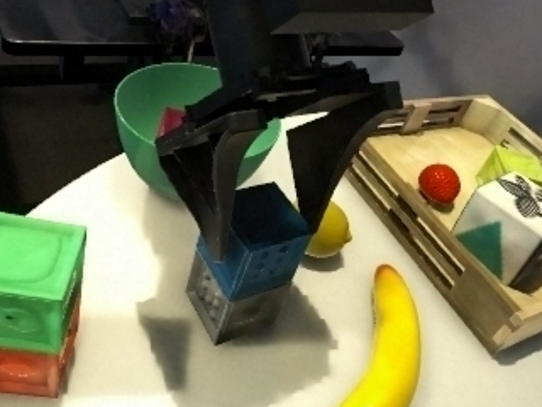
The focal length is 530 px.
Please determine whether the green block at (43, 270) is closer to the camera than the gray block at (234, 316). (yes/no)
Yes.

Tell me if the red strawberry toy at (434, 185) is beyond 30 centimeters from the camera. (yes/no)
Yes.

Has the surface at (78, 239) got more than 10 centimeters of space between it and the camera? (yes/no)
Yes.

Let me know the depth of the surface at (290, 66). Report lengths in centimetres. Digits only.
29.4

